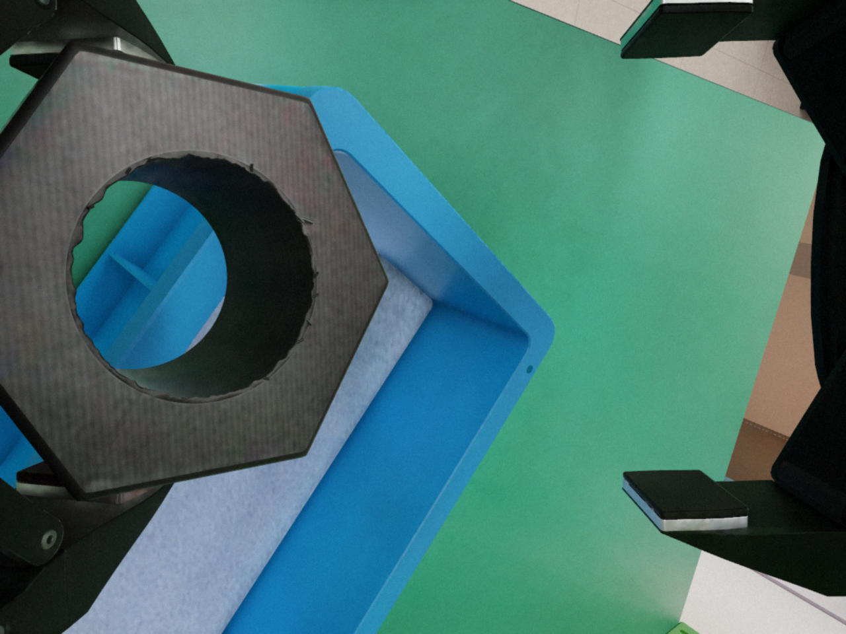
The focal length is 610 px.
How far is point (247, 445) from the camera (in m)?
0.137
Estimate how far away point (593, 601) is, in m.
0.841
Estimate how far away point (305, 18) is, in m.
0.340
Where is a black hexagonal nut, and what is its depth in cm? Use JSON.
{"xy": [301, 343], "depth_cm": 14.4}
